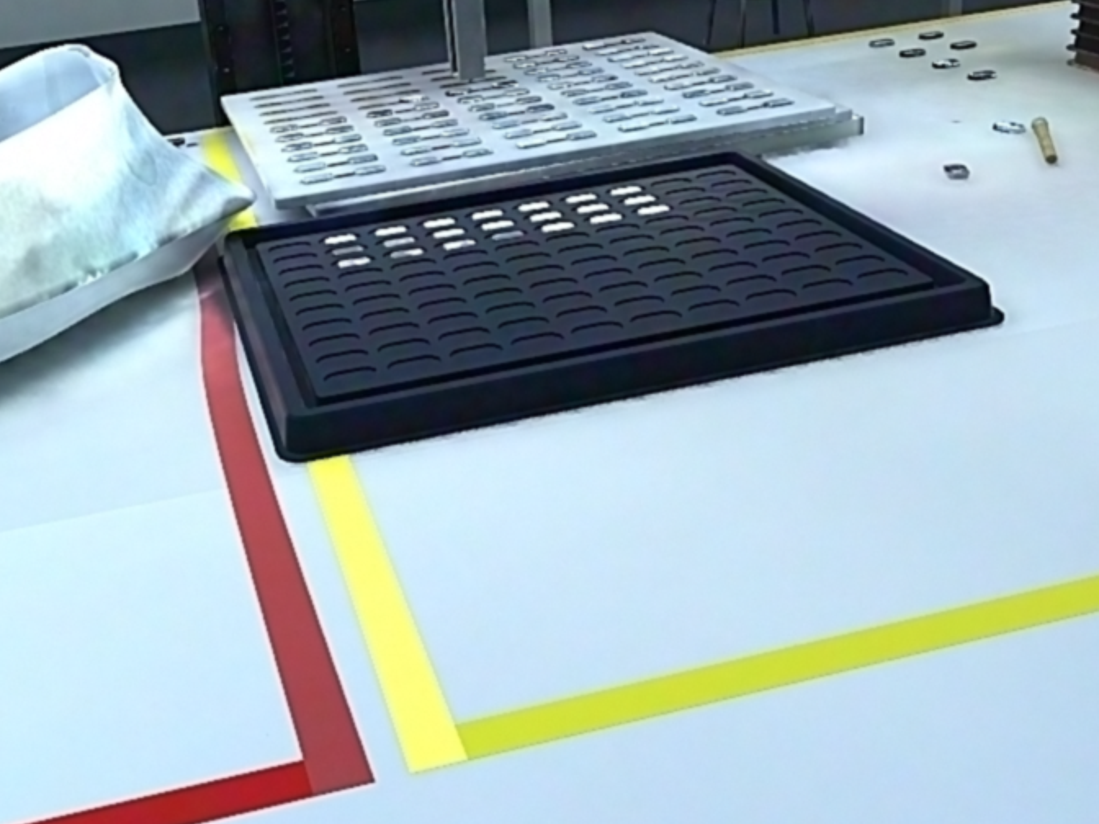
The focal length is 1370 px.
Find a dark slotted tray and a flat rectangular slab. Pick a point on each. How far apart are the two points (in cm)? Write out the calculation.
Dark slotted tray: pixel (777, 275), depth ≈ 50.7 cm
Flat rectangular slab: pixel (313, 157), depth ≈ 68.1 cm
Offset in the image plane ≈ 19.1 cm
Depth offset = 68.1 − 50.7 = 17.4 cm
Straight-line distance = √(offset in the image plane² + depth offset²) = √(19.1² + 17.4²) = 25.8 cm
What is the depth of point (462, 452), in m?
0.43
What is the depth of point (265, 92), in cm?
83.0
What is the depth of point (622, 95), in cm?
73.6
